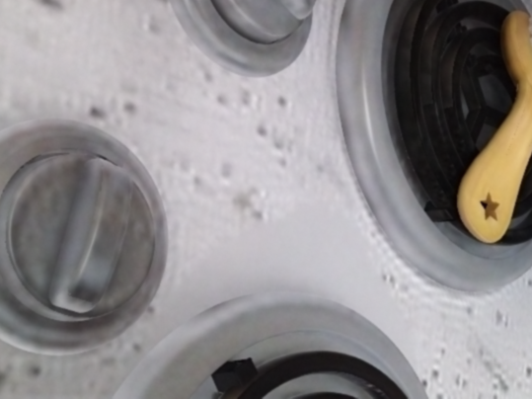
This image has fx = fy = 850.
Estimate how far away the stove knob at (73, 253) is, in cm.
18.9
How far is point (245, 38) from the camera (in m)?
0.24
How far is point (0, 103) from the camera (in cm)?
19.2
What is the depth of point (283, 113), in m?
0.26
